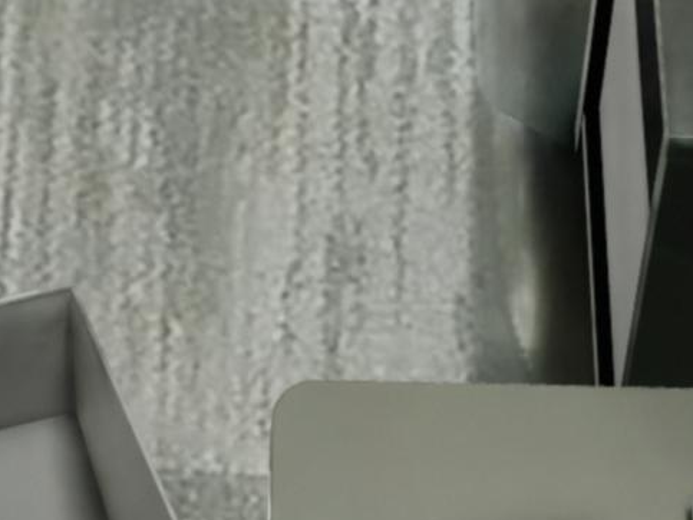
which farther the spot at <533, 412> or the open-topped container located at <0, 410>: The open-topped container located at <0, 410>.
distance between the open-topped container located at <0, 410> and the spot at <161, 188>: 0.20 meters.
the spot at <558, 178> depth value: 2.54 meters.
the spot at <465, 148> camera depth: 2.55 meters.
